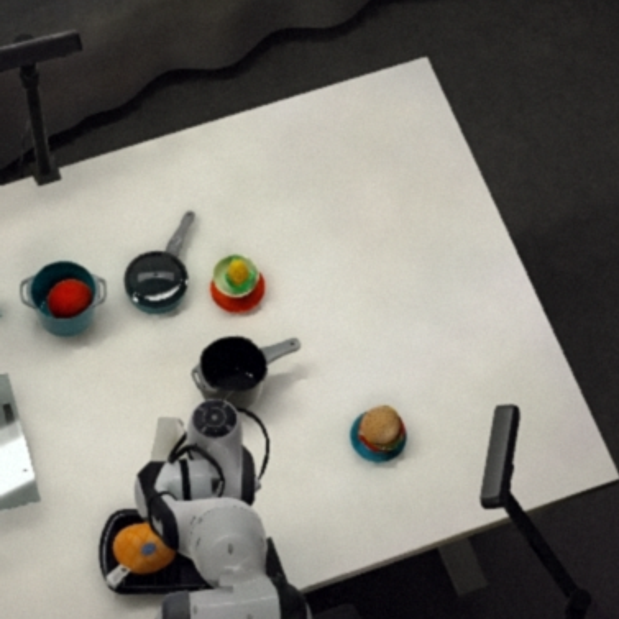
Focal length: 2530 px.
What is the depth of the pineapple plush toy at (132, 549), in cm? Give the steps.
Actual size ≈ 7.9 cm
Edges: (124, 528), (142, 572)
Size in the image = √((142 − 124)² + (572 − 528)²) = 48 px
Distance from the camera = focal length × actual size / size in the image = 2530 × 7.9 / 48 = 416.4 cm
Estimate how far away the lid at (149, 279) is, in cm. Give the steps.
Actual size ≈ 11.5 cm
Edges: (123, 279), (188, 279)
Size in the image = 188 − 123 = 65 px
Distance from the camera = focal length × actual size / size in the image = 2530 × 11.5 / 65 = 447.6 cm
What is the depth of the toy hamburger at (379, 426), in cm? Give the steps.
Actual size ≈ 7.7 cm
Edges: (366, 413), (397, 444)
Size in the image = √((397 − 366)² + (444 − 413)²) = 44 px
Distance from the camera = focal length × actual size / size in the image = 2530 × 7.7 / 44 = 442.8 cm
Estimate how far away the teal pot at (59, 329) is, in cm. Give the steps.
Actual size ≈ 13.3 cm
Edges: (29, 277), (95, 317)
Size in the image = √((95 − 29)² + (317 − 277)²) = 77 px
Distance from the camera = focal length × actual size / size in the image = 2530 × 13.3 / 77 = 437.0 cm
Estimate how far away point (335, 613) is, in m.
4.305
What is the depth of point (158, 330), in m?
4.466
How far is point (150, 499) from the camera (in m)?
3.762
